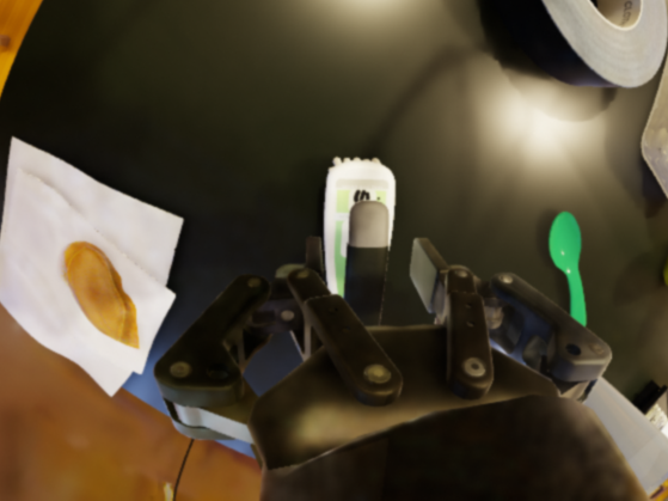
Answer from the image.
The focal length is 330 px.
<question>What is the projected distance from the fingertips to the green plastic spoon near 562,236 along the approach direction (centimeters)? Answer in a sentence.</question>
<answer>In the pointing direction, the distance still to close between the jaws and the green plastic spoon near 562,236 is 4.5 centimeters.</answer>
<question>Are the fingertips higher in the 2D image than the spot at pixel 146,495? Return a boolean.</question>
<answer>True.</answer>
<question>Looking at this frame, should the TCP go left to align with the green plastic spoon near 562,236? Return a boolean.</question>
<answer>False</answer>
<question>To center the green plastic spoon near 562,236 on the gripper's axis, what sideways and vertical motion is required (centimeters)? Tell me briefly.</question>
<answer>Go 17.3 centimeters to the right and 1.2 centimeters down.</answer>
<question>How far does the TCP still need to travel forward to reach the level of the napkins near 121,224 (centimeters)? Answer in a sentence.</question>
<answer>The approach-axis offset between the TCP and the napkins near 121,224 is 3.9 centimeters.</answer>
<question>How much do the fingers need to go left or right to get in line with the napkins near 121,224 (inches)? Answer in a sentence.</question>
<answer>Centering the tool tip on the napkins near 121,224 calls for a sideways translation of 6.5 inches to the left.</answer>
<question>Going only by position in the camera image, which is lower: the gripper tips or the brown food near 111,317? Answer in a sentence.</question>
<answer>The brown food near 111,317 is lower in the camera image.</answer>
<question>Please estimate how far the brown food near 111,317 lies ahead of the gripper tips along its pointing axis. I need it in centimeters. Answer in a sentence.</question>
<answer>Projected onto the approach axis, the distance from the fingertips to the brown food near 111,317 comes to 3.0 centimeters.</answer>
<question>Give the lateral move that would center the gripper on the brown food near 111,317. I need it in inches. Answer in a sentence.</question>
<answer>The TCP must translate sideways to align with the brown food near 111,317, by 7.5 inches to the left.</answer>
